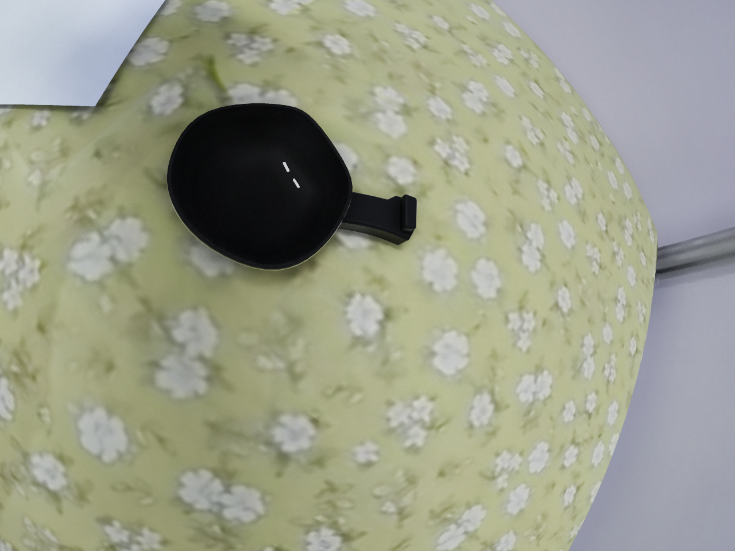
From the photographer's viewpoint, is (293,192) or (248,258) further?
(293,192)

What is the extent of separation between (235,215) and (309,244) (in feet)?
0.109

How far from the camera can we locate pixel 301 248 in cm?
12.9

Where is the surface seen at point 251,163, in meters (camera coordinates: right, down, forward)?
(-0.050, -0.048, 0.134)

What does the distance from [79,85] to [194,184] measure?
93 mm

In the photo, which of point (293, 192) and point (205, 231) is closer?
point (205, 231)

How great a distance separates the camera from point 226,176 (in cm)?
12.8

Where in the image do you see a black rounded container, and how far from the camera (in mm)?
[291, 200], 139 mm

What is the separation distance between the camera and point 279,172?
139mm

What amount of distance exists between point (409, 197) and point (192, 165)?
0.094 metres

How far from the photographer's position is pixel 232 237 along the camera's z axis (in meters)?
0.124

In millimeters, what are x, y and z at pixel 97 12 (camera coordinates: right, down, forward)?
(-158, -155, 108)

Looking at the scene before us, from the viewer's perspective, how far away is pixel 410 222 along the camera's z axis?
0.145 metres

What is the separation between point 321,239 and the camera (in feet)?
0.414

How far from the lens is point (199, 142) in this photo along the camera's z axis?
11.6cm

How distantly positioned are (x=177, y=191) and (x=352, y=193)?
0.240 ft

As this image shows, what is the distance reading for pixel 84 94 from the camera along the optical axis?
103 mm
